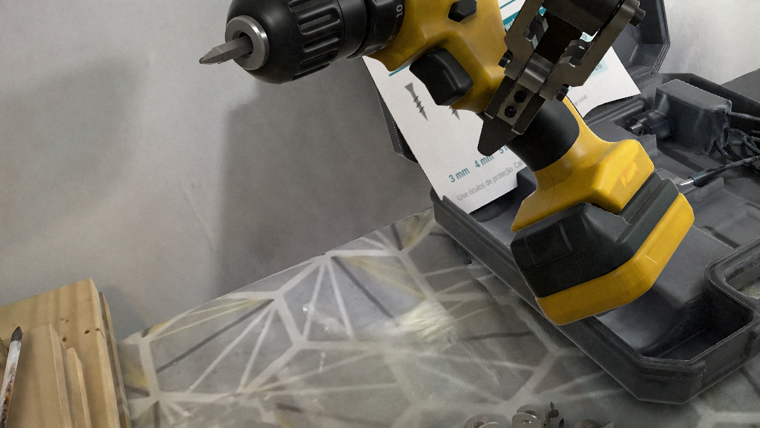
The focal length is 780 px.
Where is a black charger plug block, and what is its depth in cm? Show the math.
Position in the image: (672, 120)
Edge pixels: (676, 140), (691, 85)
Span in pixels = √((691 - 676)² + (140 - 85)²) = 57 px
Physical span ≈ 4.3 cm
Depth = focal length × physical span / span in pixels = 780 × 4.3 / 57 = 58.8 cm
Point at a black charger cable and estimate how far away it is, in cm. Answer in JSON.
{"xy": [734, 156], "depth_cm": 57.6}
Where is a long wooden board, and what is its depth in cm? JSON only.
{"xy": [113, 357], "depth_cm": 48.4}
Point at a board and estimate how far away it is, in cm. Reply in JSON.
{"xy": [67, 374], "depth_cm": 41.8}
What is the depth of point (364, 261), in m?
0.548
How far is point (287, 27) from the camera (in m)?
0.282
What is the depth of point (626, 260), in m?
0.345
